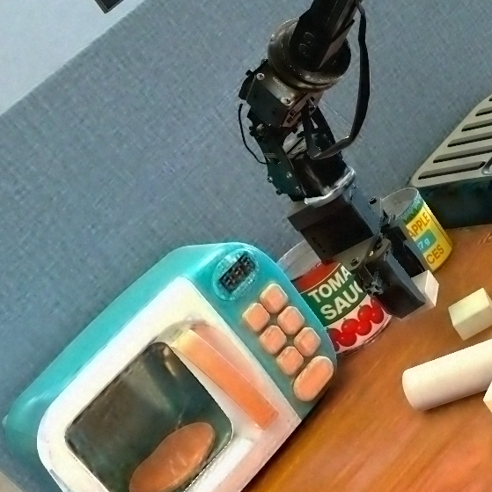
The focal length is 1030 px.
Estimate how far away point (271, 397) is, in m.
0.76
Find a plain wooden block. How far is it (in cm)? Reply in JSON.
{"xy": [467, 320], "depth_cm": 73.5}
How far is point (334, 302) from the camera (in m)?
0.82
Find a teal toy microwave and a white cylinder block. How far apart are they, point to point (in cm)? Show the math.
Teal toy microwave: pixel (191, 407), depth: about 74.2 cm
White cylinder block: pixel (460, 372), depth: about 66.5 cm
Difference across the image: about 18.1 cm
Depth difference = 74.2 - 66.5 = 7.7 cm
Straight-line distance = sqrt(difference across the image^2 + depth difference^2) = sqrt(18.1^2 + 7.7^2) = 19.7 cm
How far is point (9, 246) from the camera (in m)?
0.78
